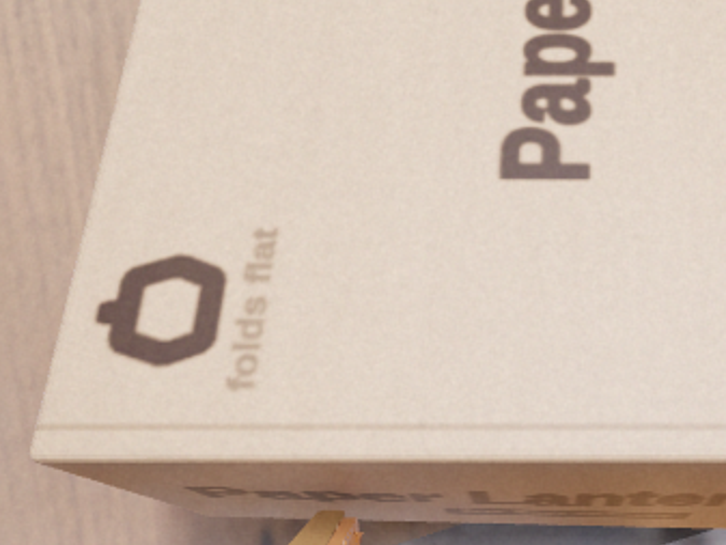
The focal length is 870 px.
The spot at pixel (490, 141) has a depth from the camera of 12.8 centimeters.
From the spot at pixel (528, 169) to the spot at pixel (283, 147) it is 3.6 centimeters.
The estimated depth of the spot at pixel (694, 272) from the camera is 11.4 centimeters.
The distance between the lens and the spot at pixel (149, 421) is 12.0 centimeters.
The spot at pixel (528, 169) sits 12.5 centimeters from the camera.
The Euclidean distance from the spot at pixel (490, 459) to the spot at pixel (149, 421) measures 4.4 centimeters.
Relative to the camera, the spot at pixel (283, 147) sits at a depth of 13.3 centimeters.
